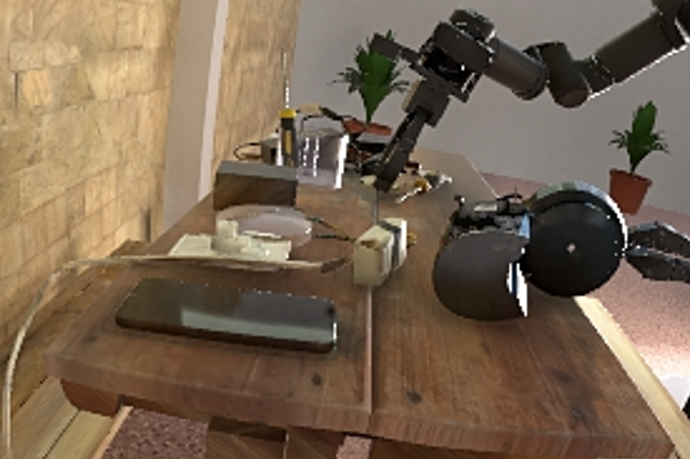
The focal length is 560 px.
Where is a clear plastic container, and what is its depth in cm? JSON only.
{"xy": [299, 151], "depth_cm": 82.7}
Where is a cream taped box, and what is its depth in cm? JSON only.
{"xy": [385, 247], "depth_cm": 53.0}
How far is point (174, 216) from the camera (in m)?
2.14
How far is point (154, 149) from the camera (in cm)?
191.4
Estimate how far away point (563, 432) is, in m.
0.36
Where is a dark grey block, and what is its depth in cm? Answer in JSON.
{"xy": [239, 179], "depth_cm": 68.4}
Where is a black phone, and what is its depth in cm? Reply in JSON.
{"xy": [174, 299], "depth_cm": 43.8}
